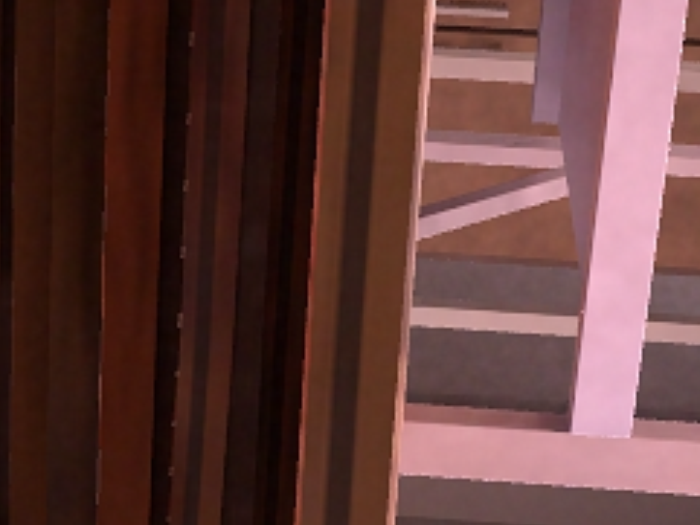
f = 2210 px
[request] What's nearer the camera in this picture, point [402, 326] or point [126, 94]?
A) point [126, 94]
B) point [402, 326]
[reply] B)
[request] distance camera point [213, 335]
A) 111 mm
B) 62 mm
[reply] A)
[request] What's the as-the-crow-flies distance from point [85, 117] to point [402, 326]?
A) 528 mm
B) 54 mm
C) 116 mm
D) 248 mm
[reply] B)
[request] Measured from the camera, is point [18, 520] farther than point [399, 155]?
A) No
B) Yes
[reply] B)
